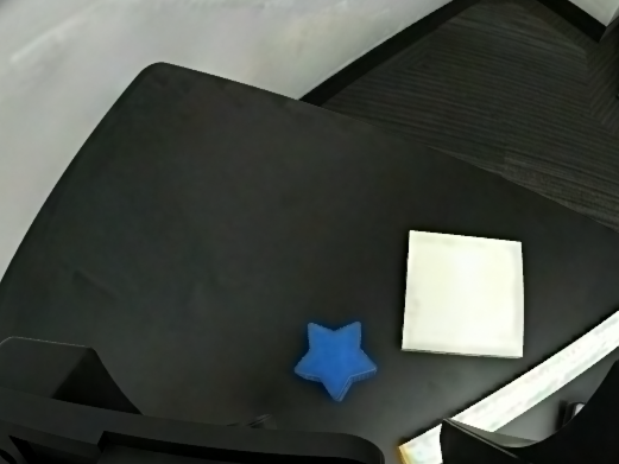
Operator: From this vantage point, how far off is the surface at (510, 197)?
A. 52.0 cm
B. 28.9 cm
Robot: B
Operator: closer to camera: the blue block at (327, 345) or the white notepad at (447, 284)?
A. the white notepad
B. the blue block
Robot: B
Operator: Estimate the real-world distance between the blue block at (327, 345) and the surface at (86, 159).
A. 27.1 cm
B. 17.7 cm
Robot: A
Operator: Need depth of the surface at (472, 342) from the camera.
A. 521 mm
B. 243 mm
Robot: B
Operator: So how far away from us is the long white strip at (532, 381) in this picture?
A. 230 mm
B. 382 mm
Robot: A
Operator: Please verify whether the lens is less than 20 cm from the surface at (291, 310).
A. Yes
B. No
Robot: B
